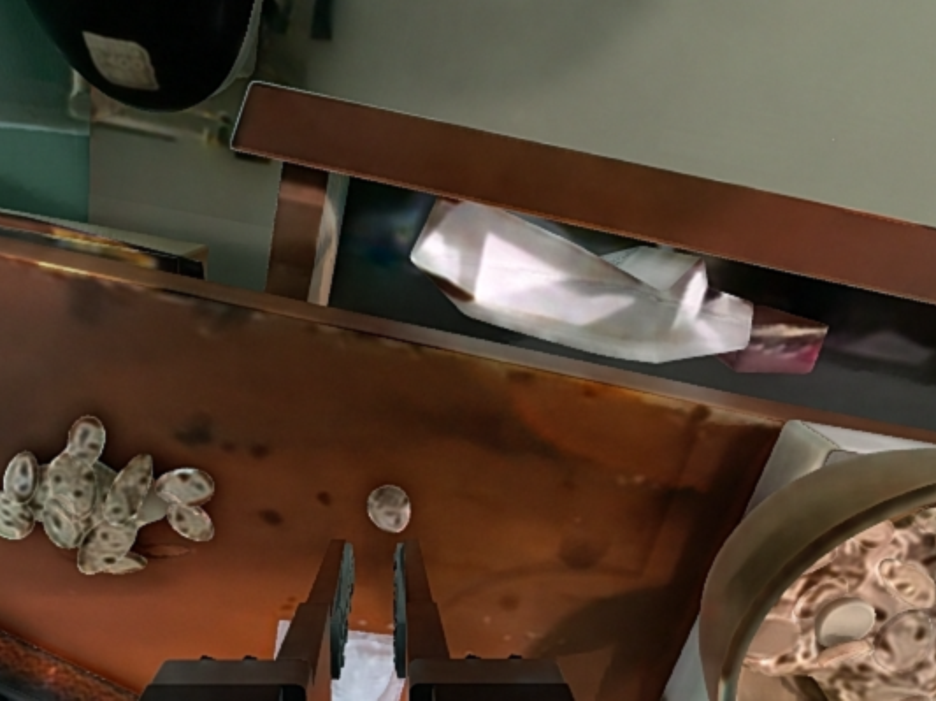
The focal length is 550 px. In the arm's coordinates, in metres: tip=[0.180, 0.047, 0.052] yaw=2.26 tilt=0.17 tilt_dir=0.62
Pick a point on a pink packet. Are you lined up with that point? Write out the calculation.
Pink packet: pixel (771, 345)
Going straight down, the gripper lands at: (377, 524)
Error right in the picture ≈ 0.184 m
Error up in the picture ≈ 0.035 m
Picture right, in the arm's axes = (cos(yaw), sin(yaw)) = (cos(2.26), sin(2.26)) = (-0.636, 0.772)
Picture up, in the arm's axes = (-sin(yaw), cos(yaw)) = (-0.772, -0.636)
Move = error right × picture right + error up × picture up = 0.184 × (-0.636, 0.772) + 0.035 × (-0.772, -0.636) = (-0.144, 0.120) m
Goal = tip + move = (0.180, 0.047) + (-0.144, 0.120) = (0.036, 0.167) m
Length of the move = √((-0.144)² + 0.120²) = 0.187 m
Lined up (within 0.02 m)? 0.187 ≥ 0.02, so no
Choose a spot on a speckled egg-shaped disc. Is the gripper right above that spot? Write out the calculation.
Speckled egg-shaped disc: pixel (396, 503)
Going straight down, the gripper lands at: (377, 524)
Error right in the picture ≈ 0.006 m
Error up in the picture ≈ 0.011 m
Picture right, in the arm's axes = (cos(yaw), sin(yaw)) = (cos(2.26), sin(2.26)) = (-0.636, 0.772)
Picture up, in the arm's axes = (-sin(yaw), cos(yaw)) = (-0.772, -0.636)
Move = error right × picture right + error up × picture up = 0.006 × (-0.636, 0.772) + 0.011 × (-0.772, -0.636) = (-0.012, -0.002) m
Goal = tip + move = (0.180, 0.047) + (-0.012, -0.002) = (0.168, 0.045) m
Length of the move = √((-0.012)² + (-0.002)²) = 0.012 m
Lined up (within 0.02 m)? 0.012 < 0.02, so yes
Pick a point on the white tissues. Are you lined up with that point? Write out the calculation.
White tissues: pixel (580, 294)
Going straight down, the gripper lands at: (377, 524)
Error right in the picture ≈ 0.086 m
Error up in the picture ≈ 0.063 m
Picture right, in the arm's axes = (cos(yaw), sin(yaw)) = (cos(2.26), sin(2.26)) = (-0.636, 0.772)
Picture up, in the arm's axes = (-sin(yaw), cos(yaw)) = (-0.772, -0.636)
Move = error right × picture right + error up × picture up = 0.086 × (-0.636, 0.772) + 0.063 × (-0.772, -0.636) = (-0.103, 0.026) m
Goal = tip + move = (0.180, 0.047) + (-0.103, 0.026) = (0.077, 0.073) m
Length of the move = √((-0.103)² + 0.026²) = 0.106 m
Lined up (within 0.02 m)? 0.106 ≥ 0.02, so no
